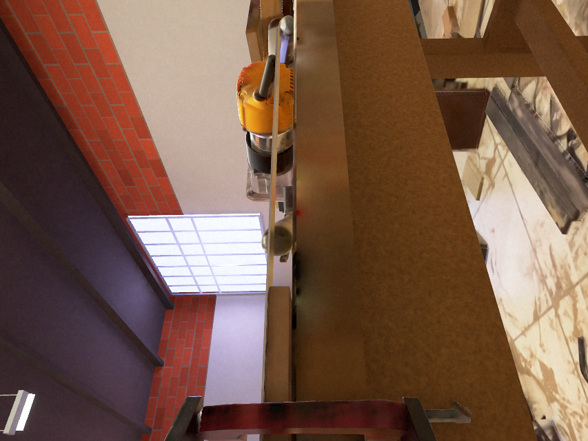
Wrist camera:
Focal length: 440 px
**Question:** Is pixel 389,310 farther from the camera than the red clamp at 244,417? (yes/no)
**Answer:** yes

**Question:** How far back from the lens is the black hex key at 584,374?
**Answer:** approximately 89.4 cm

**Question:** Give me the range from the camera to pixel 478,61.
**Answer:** approximately 82.4 cm

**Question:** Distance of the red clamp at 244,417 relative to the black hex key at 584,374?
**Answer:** approximately 100.3 cm

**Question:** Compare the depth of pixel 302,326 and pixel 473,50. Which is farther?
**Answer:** pixel 473,50

